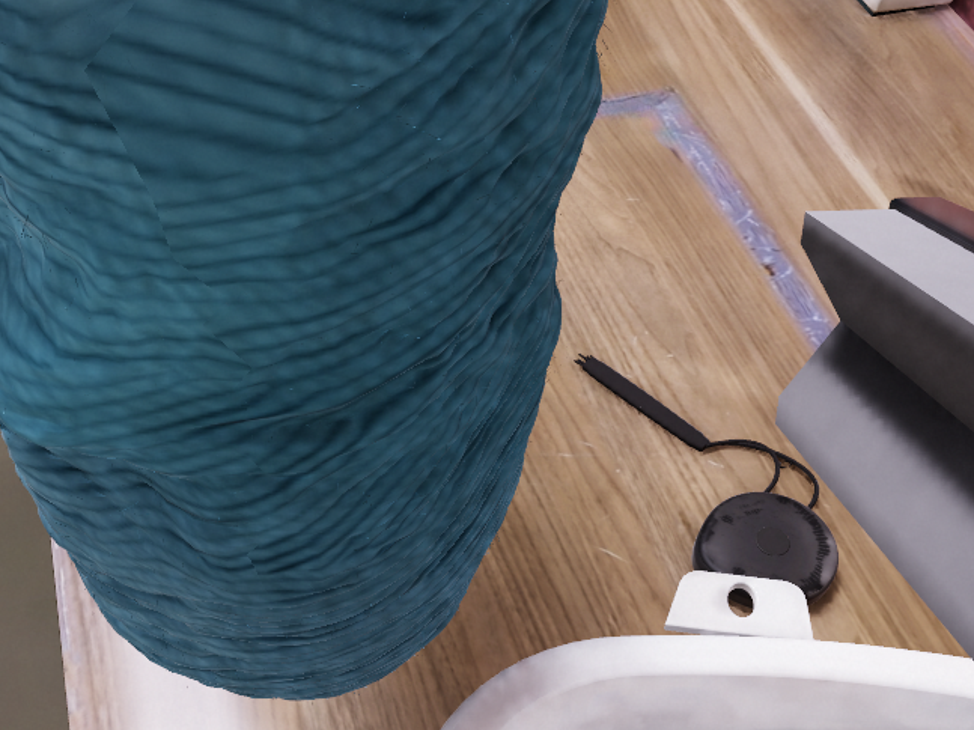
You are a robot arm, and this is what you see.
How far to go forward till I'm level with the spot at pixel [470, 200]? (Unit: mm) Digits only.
42
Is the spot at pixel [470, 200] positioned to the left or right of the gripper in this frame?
right
